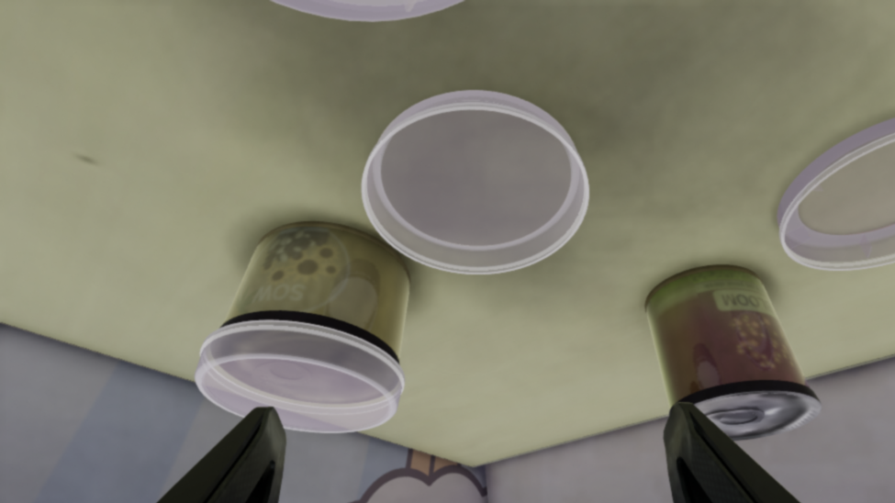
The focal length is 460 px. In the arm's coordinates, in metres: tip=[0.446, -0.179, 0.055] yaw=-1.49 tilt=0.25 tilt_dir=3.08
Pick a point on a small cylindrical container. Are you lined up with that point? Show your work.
Small cylindrical container: pixel (719, 314)
Spot straight below the gripper: (484, 174)
Error right in the picture ≈ 0.103 m
Error up in the picture ≈ -0.054 m
Picture right, in the arm's axes = (cos(yaw), sin(yaw)) = (cos(-1.49), sin(-1.49)) = (0.081, -0.997)
Picture up, in the arm's axes = (-sin(yaw), cos(yaw)) = (0.997, 0.081)
Move = error right * picture right + error up * picture up = 0.103 * (0.081, -0.997) + (-0.054) * (0.997, 0.081) = (-0.045, -0.107) m
Goal = tip + move = (0.446, -0.179) + (-0.045, -0.107) = (0.401, -0.286) m
Distance to move = sqrt((-0.045)^2 + (-0.107)^2) = 0.116 m
Lined up (within 0.02 m)? 0.116 >= 0.02, so no
